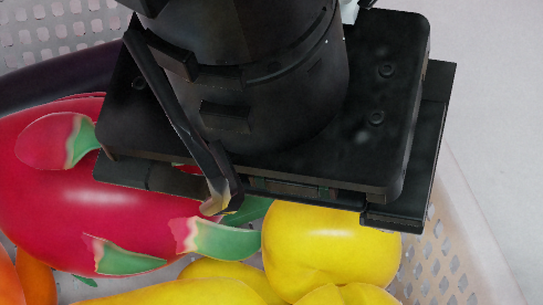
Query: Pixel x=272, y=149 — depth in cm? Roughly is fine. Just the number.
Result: 34
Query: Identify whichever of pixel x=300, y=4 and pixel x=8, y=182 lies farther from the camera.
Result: pixel x=8, y=182
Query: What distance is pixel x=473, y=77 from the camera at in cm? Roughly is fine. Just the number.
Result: 69
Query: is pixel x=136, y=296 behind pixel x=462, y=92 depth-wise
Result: no
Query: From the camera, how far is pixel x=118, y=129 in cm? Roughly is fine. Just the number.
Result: 36
